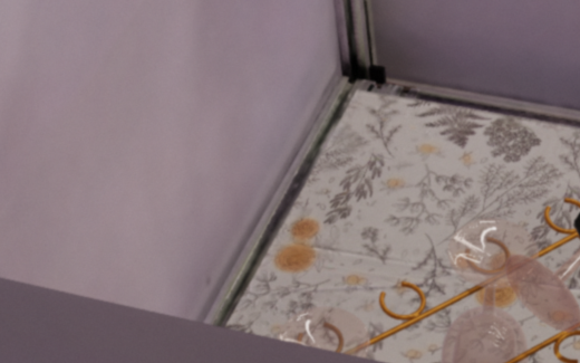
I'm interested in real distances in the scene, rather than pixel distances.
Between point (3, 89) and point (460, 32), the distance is 0.79 metres.
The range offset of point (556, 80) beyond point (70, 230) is 0.51 metres.
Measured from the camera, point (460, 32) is 2.73 metres away.
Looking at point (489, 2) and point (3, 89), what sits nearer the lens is point (3, 89).
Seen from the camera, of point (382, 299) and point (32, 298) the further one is point (382, 299).
